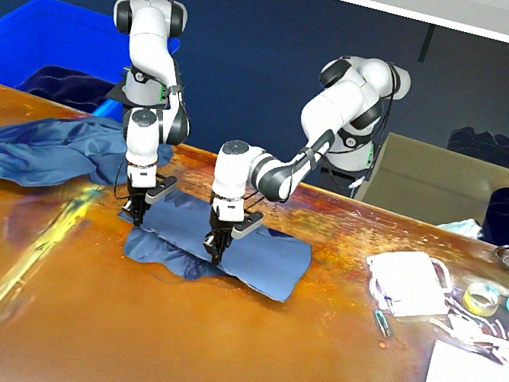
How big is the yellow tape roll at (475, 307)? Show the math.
Actual size ≈ 9.4 cm
Edge pixels: (466, 292), (497, 307)
Size in the image = √((497 - 466)² + (307 - 292)²) = 34 px
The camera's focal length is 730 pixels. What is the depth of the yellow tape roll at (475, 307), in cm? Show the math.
Depth = focal length × actual size / size in the image = 730 × 9.4 / 34 = 201.8 cm
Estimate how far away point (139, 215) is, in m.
2.126
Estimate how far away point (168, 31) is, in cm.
222.8
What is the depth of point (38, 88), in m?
3.359
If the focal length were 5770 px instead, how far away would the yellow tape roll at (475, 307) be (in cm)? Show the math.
Depth = focal length × actual size / size in the image = 5770 × 9.4 / 34 = 1595.2 cm
